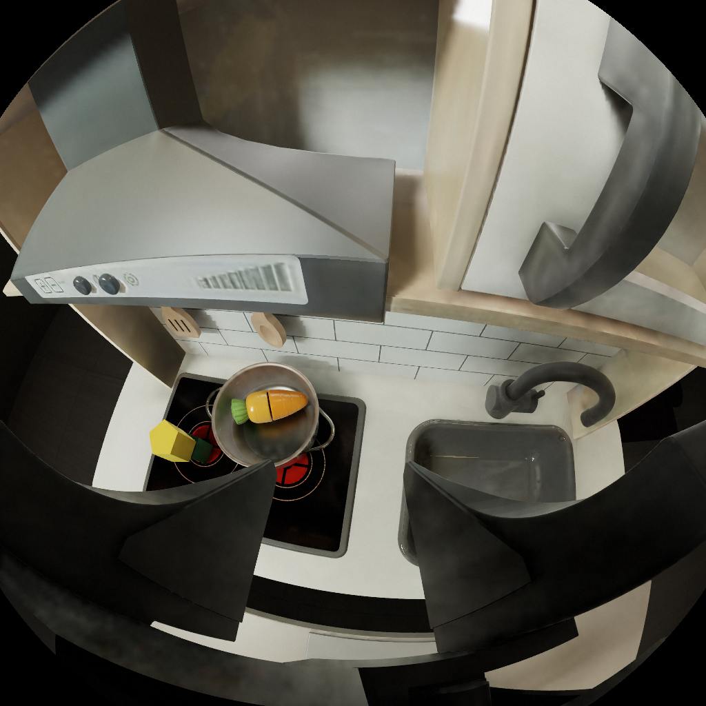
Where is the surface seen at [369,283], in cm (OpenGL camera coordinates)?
(0.5, 2.2, -9.0)

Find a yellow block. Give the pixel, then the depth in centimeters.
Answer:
(167, 435), 25.4 centimeters

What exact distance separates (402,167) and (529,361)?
25.9 centimetres

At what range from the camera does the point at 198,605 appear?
0.047 m

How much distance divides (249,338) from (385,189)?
0.280 metres

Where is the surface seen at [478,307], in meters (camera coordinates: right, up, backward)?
(0.045, 0.016, -0.097)

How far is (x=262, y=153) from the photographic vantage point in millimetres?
93

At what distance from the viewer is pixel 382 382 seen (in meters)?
0.373

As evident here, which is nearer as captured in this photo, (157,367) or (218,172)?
(218,172)

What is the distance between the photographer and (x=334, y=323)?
293 mm

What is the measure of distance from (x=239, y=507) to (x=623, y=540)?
9.4 centimetres

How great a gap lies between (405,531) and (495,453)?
7.26 inches

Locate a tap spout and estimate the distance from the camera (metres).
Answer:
(553, 374), 0.239 metres

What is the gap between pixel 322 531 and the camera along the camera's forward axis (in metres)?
0.277

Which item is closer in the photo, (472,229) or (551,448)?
(472,229)

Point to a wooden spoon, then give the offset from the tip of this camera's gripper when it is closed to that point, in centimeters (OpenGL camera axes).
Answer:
(258,319), offset (-8.2, 8.2, -14.3)

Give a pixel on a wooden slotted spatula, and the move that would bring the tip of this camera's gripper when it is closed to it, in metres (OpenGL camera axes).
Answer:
(185, 325), offset (-0.182, 0.082, -0.170)

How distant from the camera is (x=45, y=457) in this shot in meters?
0.778

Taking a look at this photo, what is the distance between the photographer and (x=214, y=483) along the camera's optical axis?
2.84 inches

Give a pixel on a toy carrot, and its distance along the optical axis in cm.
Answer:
[285, 402], 32.2 cm

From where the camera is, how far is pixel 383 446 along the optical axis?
0.330 meters
